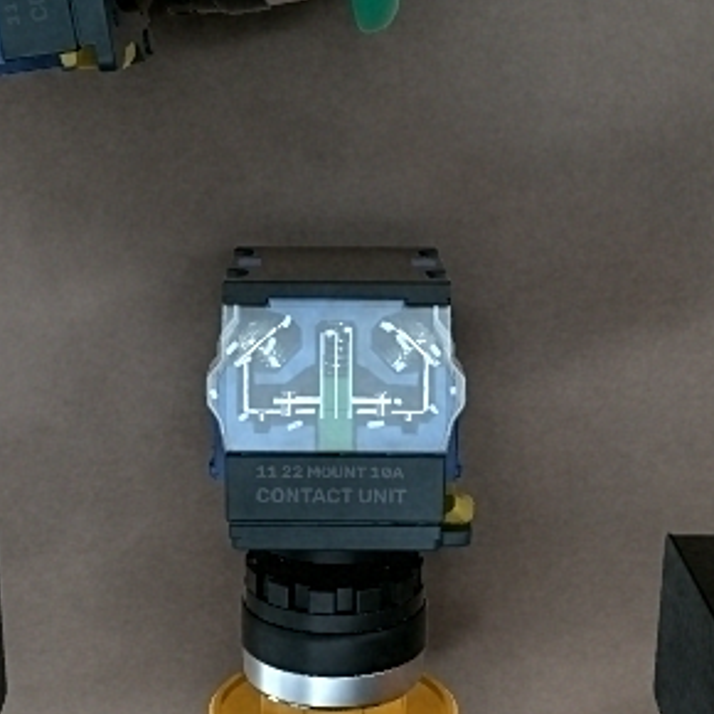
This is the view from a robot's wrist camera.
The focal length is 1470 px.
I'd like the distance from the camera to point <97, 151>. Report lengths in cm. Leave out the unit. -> 23.0
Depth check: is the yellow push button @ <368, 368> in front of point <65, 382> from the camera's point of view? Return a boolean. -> True
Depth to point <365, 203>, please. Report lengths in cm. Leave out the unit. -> 23.3
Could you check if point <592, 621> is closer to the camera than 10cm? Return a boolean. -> False
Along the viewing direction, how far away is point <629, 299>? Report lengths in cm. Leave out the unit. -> 23.9
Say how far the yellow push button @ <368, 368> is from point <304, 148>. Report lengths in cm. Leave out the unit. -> 4.2
